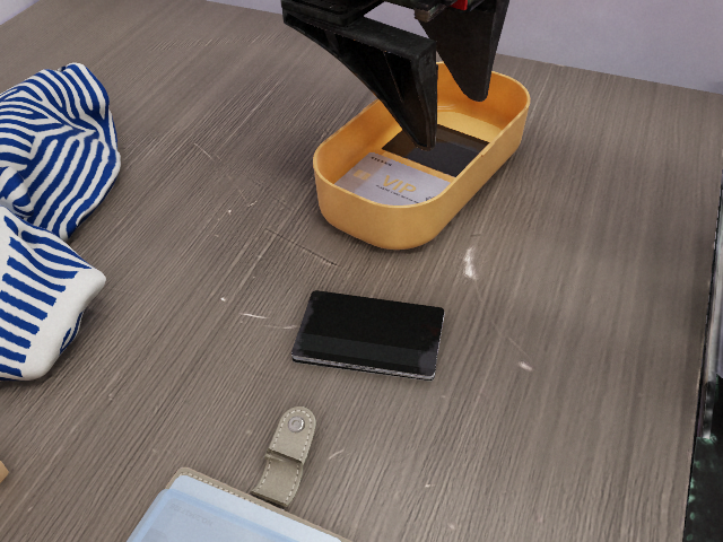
Operator: how long is the black credit card at 417,332
In centimeters, please.
Robot: 8.5 cm.
Operator: From the camera, how far is the black credit card at 417,332? In centimeters, please.
Robot: 44.1 cm.
